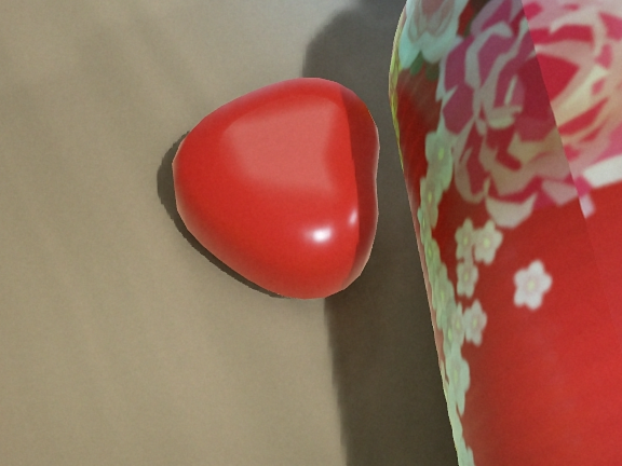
Say the depth of the spot at pixel (x=548, y=39).
A: 14.0 cm B: 5.7 cm C: 8.9 cm
Answer: A
Say the depth of the red heart shaped ornament located at (x=252, y=199).
A: 10.9 cm B: 19.3 cm C: 34.0 cm
Answer: B
Say the depth of the spot at pixel (x=562, y=201).
A: 13.1 cm B: 20.3 cm C: 31.6 cm D: 49.1 cm
Answer: A
Say the depth of the spot at pixel (x=257, y=201).
A: 19.2 cm B: 9.0 cm C: 4.2 cm D: 2.0 cm
Answer: A
